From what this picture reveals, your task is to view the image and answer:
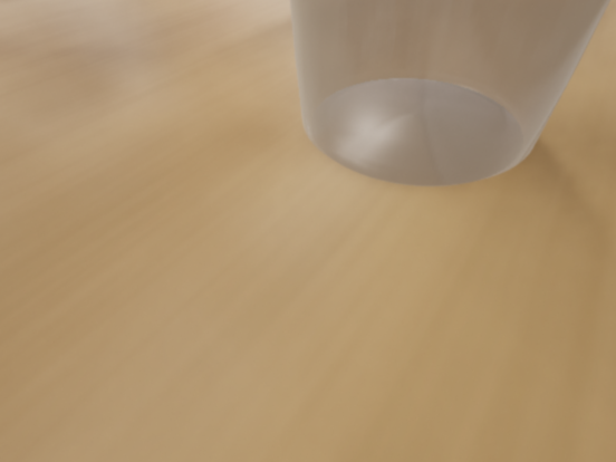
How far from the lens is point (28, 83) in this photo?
0.137 meters

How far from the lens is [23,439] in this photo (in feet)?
0.161

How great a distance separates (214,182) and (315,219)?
0.096ft

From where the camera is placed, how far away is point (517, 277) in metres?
0.062

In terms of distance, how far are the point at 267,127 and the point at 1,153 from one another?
0.247 feet

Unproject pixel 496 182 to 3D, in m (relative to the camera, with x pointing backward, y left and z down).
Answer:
(-0.081, -0.046, -0.012)

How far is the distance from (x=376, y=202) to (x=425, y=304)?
0.028 metres

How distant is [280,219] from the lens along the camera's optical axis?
77 mm

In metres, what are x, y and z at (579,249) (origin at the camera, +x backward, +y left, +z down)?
(-0.065, -0.055, 0.004)

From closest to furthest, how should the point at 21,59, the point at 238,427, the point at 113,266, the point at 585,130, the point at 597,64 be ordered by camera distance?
the point at 238,427
the point at 113,266
the point at 585,130
the point at 597,64
the point at 21,59

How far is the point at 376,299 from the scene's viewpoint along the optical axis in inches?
2.39

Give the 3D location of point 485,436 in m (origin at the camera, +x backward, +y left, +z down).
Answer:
(-0.044, -0.025, 0.028)

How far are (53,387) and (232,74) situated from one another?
0.116 meters

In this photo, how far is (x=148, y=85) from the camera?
0.130m

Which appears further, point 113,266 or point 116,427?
point 113,266

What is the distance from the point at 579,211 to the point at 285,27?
0.153 meters

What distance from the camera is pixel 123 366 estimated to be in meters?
0.055

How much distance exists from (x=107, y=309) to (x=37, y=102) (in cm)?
10.2

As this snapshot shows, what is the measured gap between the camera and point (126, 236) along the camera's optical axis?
0.250ft

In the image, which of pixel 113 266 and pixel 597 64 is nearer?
pixel 113 266

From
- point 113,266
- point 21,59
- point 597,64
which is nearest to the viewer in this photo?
point 113,266

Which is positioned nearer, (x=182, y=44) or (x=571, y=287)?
(x=571, y=287)

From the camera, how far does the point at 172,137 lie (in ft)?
0.340
